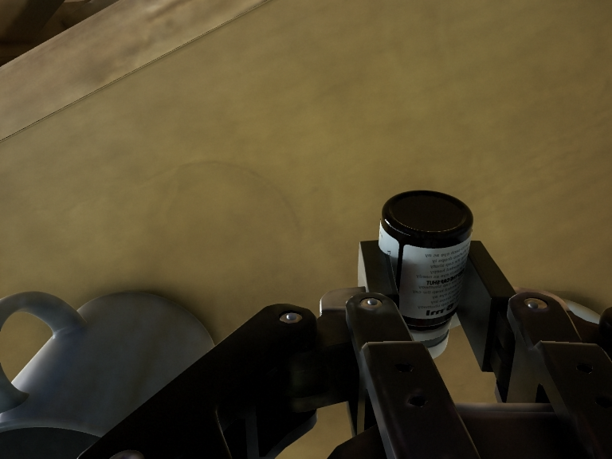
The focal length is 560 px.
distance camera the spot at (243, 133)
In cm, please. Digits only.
22.5
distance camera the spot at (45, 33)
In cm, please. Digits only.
48.7
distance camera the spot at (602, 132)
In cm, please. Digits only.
22.2
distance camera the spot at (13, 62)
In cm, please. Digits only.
22.4
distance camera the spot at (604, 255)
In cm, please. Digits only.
24.6
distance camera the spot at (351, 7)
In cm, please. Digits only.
20.5
